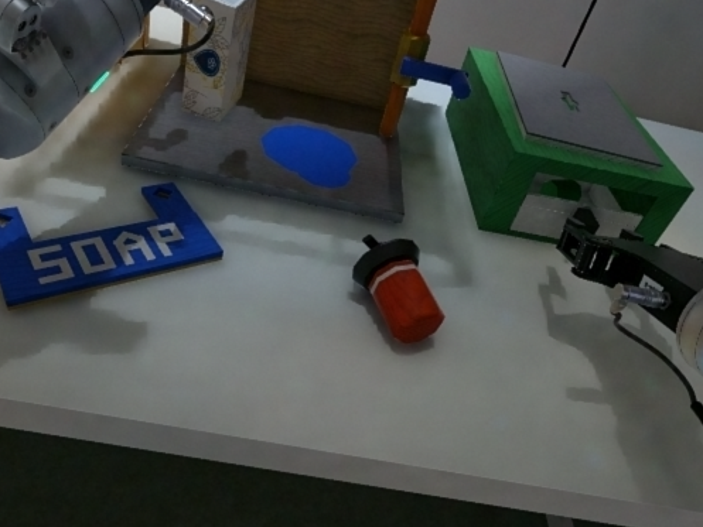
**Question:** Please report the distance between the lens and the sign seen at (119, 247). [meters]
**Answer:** 0.366m, roughly.

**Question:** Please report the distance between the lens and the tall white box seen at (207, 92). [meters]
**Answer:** 0.490m, roughly.

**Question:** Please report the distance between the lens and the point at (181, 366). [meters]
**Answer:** 0.321m, roughly.

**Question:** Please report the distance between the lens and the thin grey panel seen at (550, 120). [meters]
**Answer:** 0.488m, roughly.

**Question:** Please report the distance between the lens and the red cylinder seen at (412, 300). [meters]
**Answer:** 0.356m, roughly.

